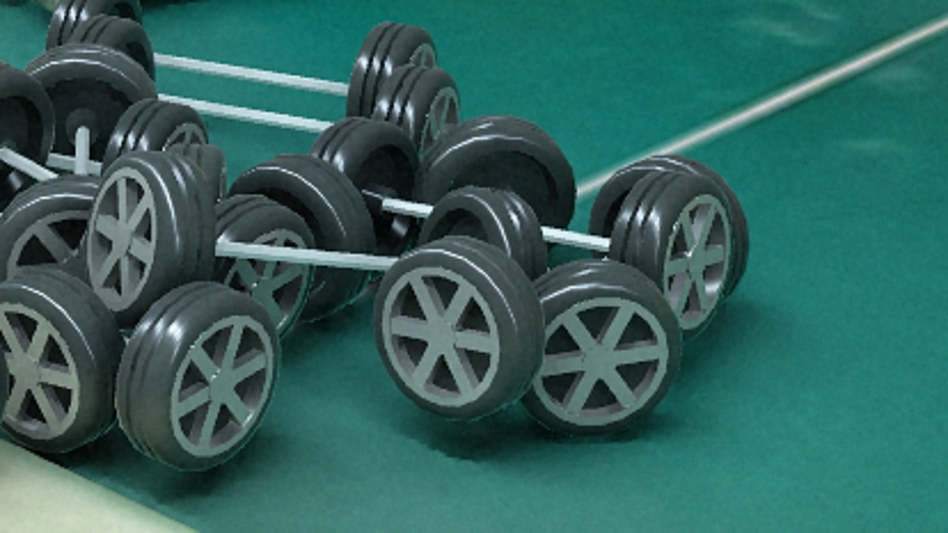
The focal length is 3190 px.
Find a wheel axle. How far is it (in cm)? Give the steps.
Pixel: (184, 358)
Edge pixels: (153, 458), (237, 290)
Size in the image = √((237 − 153)² + (458 − 290)²) = 188 px
Physical size ≈ 2.0 cm
Depth = focal length × physical size ÷ size in the image = 3190 × 2.0 ÷ 188 = 33.9 cm
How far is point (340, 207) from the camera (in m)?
0.389
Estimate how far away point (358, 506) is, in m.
0.356
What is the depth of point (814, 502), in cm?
36.0
